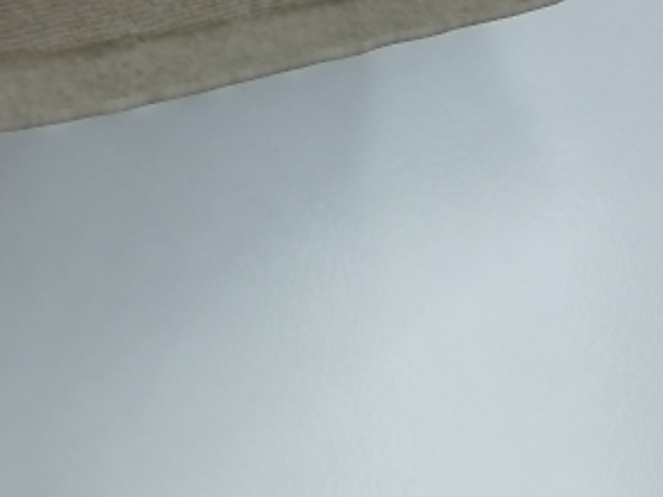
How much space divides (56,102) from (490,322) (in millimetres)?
185

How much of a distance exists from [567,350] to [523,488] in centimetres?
4.3

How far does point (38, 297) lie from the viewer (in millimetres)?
318

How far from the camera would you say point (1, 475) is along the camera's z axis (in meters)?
0.313

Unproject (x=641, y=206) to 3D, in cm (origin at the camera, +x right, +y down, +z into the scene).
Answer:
(9.8, -1.3, 41.5)

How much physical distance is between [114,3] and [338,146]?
0.366 feet

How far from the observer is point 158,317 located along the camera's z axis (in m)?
0.334

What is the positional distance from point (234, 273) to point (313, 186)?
33 millimetres

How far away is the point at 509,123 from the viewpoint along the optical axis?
39.0cm

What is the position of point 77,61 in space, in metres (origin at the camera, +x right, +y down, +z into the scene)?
(-0.047, -0.035, 0.244)

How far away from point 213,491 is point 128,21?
134 millimetres

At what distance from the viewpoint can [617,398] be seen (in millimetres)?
408

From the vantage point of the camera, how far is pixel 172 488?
335 millimetres

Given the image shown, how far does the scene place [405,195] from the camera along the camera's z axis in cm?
37.1

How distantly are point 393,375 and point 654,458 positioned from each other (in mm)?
101

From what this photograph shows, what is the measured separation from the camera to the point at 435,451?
1.228 feet

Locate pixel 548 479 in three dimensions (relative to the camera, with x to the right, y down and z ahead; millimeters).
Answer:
(64, 68, 394)

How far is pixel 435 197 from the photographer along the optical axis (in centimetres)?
37.6
